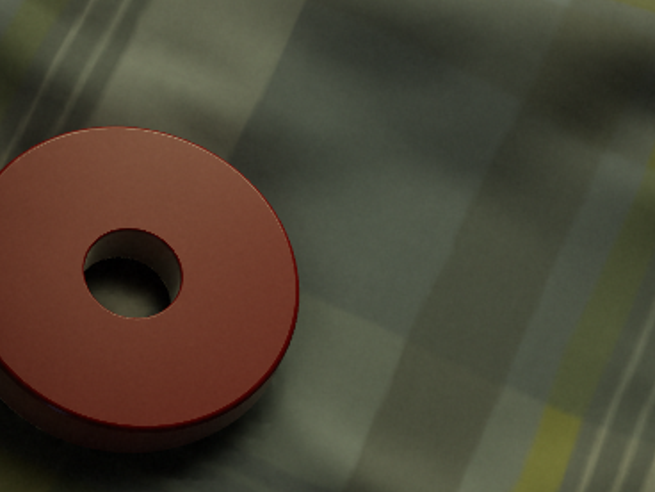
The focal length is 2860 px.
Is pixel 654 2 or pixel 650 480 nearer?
pixel 650 480

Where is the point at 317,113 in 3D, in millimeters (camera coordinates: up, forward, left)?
(19, 400, 1)

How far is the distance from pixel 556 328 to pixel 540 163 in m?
0.025

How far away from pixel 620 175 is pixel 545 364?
3.2 cm

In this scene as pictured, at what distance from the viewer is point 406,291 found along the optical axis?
1.286 feet

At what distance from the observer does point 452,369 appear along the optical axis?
388mm

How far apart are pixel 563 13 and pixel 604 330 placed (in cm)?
4.8

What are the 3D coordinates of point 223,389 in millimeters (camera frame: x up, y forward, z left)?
(-18, 368, 13)

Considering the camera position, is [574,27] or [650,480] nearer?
[650,480]

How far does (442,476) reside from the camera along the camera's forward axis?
1.245ft

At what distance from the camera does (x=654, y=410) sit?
0.392m

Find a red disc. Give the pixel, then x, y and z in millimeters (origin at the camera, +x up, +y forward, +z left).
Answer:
(91, 398), at (-19, 363, 30)

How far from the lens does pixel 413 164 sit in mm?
402

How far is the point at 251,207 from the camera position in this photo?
1.253 ft

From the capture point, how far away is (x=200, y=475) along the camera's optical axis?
36.9 cm

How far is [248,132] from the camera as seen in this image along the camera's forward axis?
15.57 inches
